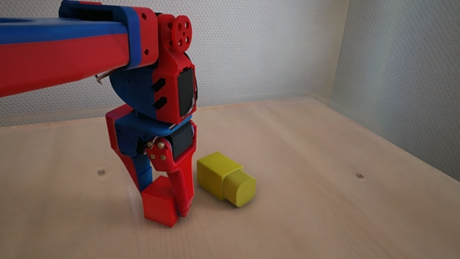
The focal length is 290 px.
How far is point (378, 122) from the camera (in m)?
0.613
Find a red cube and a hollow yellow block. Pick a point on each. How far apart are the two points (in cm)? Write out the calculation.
Red cube: at (157, 209), depth ~ 26.7 cm
Hollow yellow block: at (229, 186), depth ~ 28.9 cm
Gap across the image ~ 6.7 cm
Depth gap = 28.9 - 26.7 = 2.2 cm
Distance = sqrt(gap across the image**2 + depth gap**2) = sqrt(6.7**2 + 2.2**2) = 7.1 cm
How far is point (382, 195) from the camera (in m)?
0.322
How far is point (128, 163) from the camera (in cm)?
26.5
